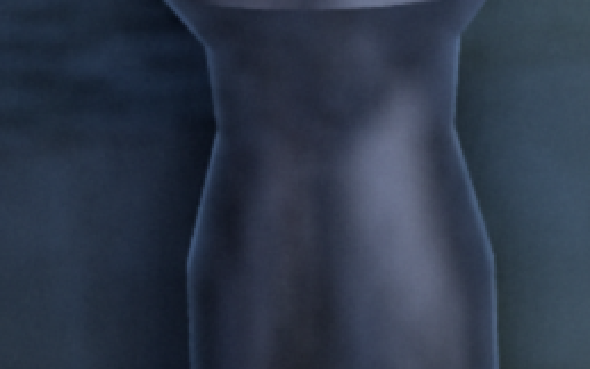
Input: The spot at pixel (522, 203) and the spot at pixel (315, 3): which one is nearer to the camera?
Output: The spot at pixel (315, 3).
Input: Of the spot at pixel (83, 224) and the spot at pixel (468, 265), which is a longer way from the camera?
Output: The spot at pixel (83, 224).
Input: What is the depth value of the spot at pixel (17, 3)?
Output: Approximately 4.4 inches.
Input: Is the spot at pixel (511, 58) nearer to the camera than the spot at pixel (358, 74), or the other way round?
Output: The spot at pixel (358, 74).
Input: Between the spot at pixel (358, 74) and the spot at pixel (83, 224), how far is it?
Output: Approximately 1.6 inches.
Input: Kindly provide the distance between the spot at pixel (522, 203) and the spot at pixel (511, 58).
Output: Approximately 0.5 inches.
